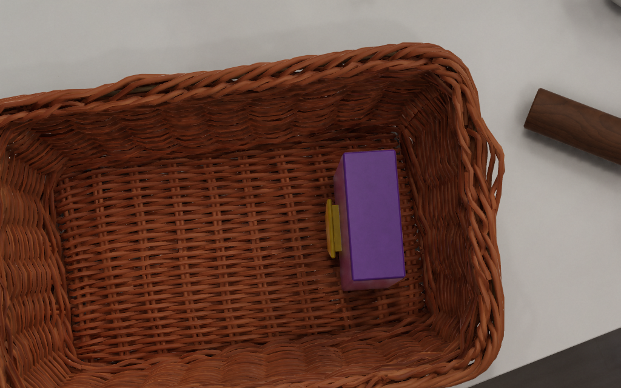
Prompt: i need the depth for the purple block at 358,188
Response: approx. 0.756 metres

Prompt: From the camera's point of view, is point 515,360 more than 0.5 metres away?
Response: yes

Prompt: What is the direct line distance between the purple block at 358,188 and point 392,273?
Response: approx. 0.051 metres

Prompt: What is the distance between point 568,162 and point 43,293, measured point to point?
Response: approx. 0.335 metres

